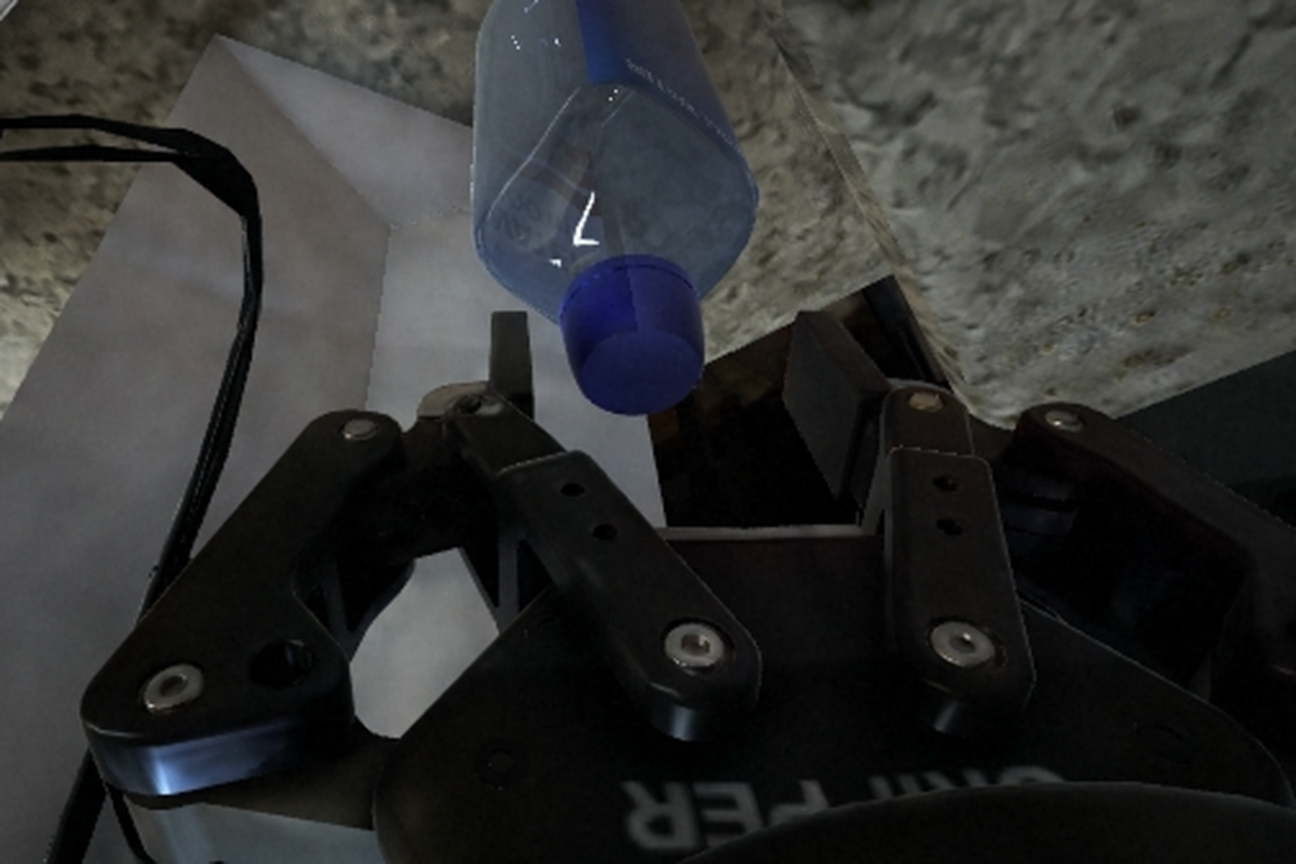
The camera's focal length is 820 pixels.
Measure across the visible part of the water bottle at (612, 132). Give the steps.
Actual size: about 7.2 cm
Opposite edges: (473, 132), (735, 132)
Size in pixels = 735 - 473 = 262 px
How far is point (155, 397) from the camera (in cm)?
17.9
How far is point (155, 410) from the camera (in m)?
0.177
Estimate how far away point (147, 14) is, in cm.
28.8
